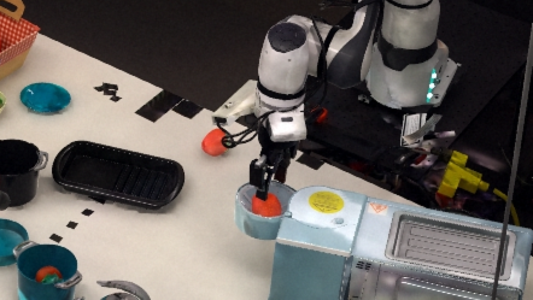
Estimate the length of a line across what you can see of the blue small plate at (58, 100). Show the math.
Physical span ≈ 10.3 cm
Edge pixels: (20, 96), (71, 96)
Span in the image = 71 − 20 = 51 px
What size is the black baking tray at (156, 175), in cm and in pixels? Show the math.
Physical span ≈ 25.6 cm
Edge pixels: (54, 161), (180, 189)
Span in the image = √((180 − 54)² + (189 − 161)²) = 129 px
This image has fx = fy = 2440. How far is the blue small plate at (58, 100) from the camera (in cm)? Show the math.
Distance from the camera = focal length × physical span / span in the image = 2440 × 10.3 / 51 = 492.8 cm
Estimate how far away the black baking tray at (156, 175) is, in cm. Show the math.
Distance from the camera = focal length × physical span / span in the image = 2440 × 25.6 / 129 = 484.2 cm
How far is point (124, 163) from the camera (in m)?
4.841
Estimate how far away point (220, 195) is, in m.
4.793
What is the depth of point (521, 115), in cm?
303.5
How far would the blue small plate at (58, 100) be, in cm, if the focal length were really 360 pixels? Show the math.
Distance from the camera = focal length × physical span / span in the image = 360 × 10.3 / 51 = 72.7 cm
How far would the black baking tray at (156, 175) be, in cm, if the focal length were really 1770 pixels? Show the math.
Distance from the camera = focal length × physical span / span in the image = 1770 × 25.6 / 129 = 351.3 cm
